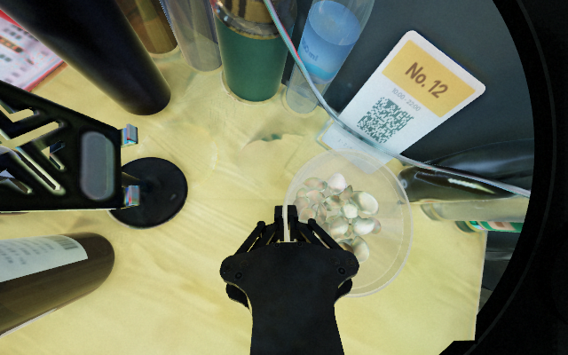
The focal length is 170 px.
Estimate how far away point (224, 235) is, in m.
0.24
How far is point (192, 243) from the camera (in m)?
0.23
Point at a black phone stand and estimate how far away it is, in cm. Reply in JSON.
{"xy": [140, 182], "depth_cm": 19.9}
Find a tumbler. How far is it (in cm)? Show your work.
Location: (114, 43)
Edges: (71, 67), (120, 8)
Apparent size = sqrt((120 - 71)**2 + (67 - 8)**2) = 77 px
Physical size ~ 7.7 cm
Depth = focal length * physical size / apparent size = 170 * 7.7 / 77 = 17.0 cm
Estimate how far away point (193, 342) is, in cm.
21.3
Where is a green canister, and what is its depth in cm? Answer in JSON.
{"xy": [259, 72], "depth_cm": 23.4}
